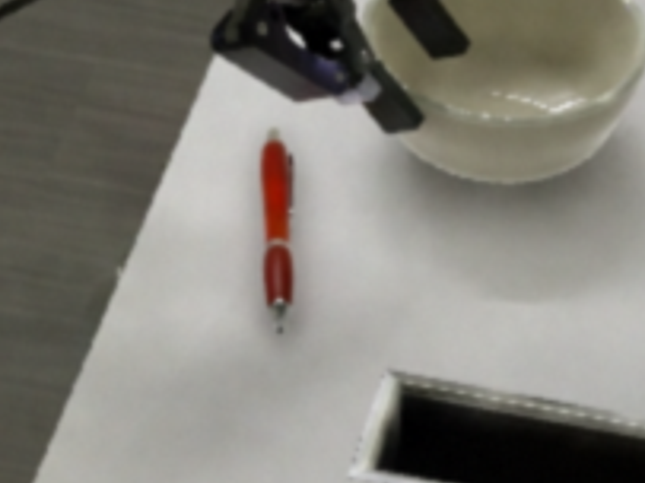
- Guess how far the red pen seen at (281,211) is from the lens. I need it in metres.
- 2.06 m from the camera.
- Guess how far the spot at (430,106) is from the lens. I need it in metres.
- 2.04 m from the camera.
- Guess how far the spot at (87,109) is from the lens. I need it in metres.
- 3.52 m from the camera.
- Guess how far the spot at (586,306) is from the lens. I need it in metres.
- 2.04 m from the camera.
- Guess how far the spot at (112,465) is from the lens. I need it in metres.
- 1.95 m from the camera.
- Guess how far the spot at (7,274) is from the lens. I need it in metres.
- 3.37 m from the camera.
